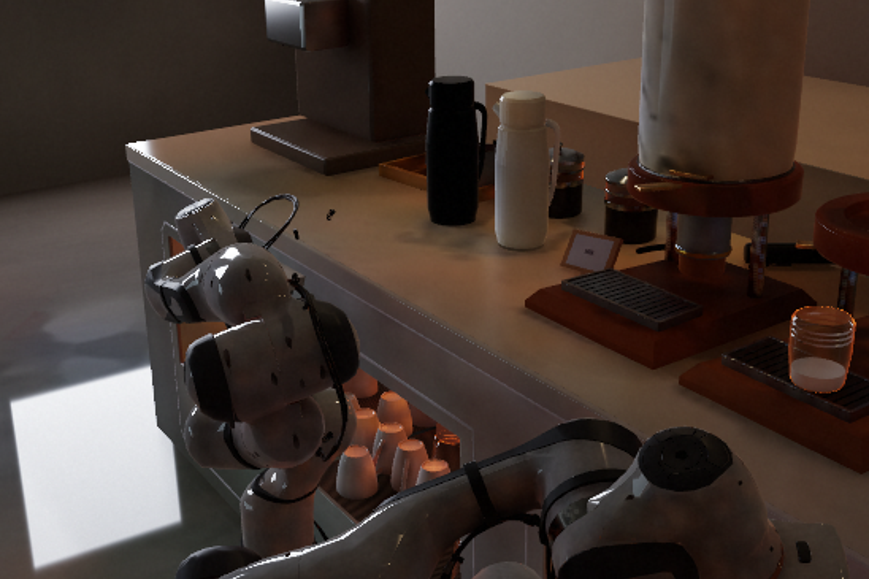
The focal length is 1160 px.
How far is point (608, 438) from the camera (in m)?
1.019
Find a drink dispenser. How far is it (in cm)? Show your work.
Location: (696, 103)
Endpoints: (642, 39), (805, 46)
Size in the image = √((805 − 642)² + (46 − 39)²) = 163 px
Actual size ≈ 21.0 cm
Depth = focal length × actual size / size in the image = 1160 × 21.0 / 163 = 149.4 cm
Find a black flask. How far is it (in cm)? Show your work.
Location: (446, 127)
Endpoints: (455, 93), (457, 225)
Size in the image = √((457 − 455)² + (225 − 93)²) = 132 px
Actual size ≈ 24.0 cm
Depth = focal length × actual size / size in the image = 1160 × 24.0 / 132 = 210.9 cm
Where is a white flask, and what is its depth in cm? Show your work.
Location: (527, 176)
Endpoints: (526, 111), (528, 250)
Size in the image = √((528 − 526)² + (250 − 111)²) = 139 px
Actual size ≈ 23.9 cm
Depth = focal length × actual size / size in the image = 1160 × 23.9 / 139 = 199.5 cm
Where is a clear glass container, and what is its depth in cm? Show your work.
Location: (812, 325)
Endpoints: (814, 391), (825, 306)
Size in the image = √((825 − 814)² + (391 − 306)²) = 86 px
Actual size ≈ 10.0 cm
Depth = focal length × actual size / size in the image = 1160 × 10.0 / 86 = 134.9 cm
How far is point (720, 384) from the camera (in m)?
1.424
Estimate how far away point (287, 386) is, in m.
1.389
